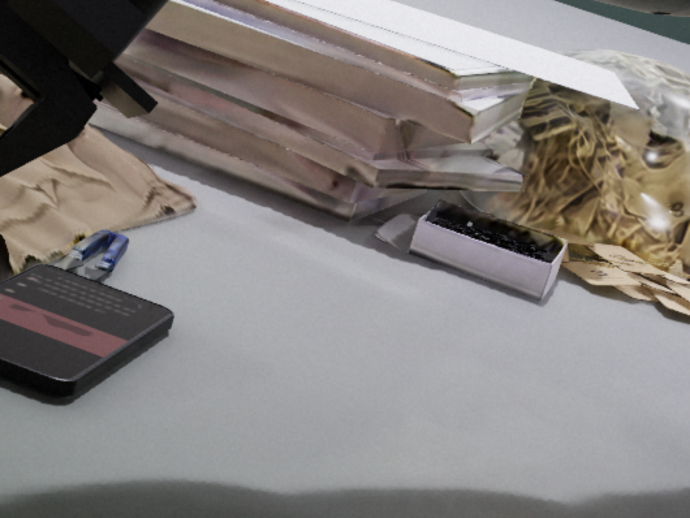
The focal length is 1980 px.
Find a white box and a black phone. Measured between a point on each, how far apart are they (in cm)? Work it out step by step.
White box: at (469, 257), depth ≈ 137.0 cm
Black phone: at (60, 355), depth ≈ 91.6 cm
Gap in the image plane ≈ 22.1 cm
Depth gap = 137.0 − 91.6 = 45.4 cm
Total distance = √(gap in the image plane² + depth gap²) = √(22.1² + 45.4²) = 50.5 cm
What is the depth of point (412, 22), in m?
1.565
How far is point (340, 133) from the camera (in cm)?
140.1
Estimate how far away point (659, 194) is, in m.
1.607
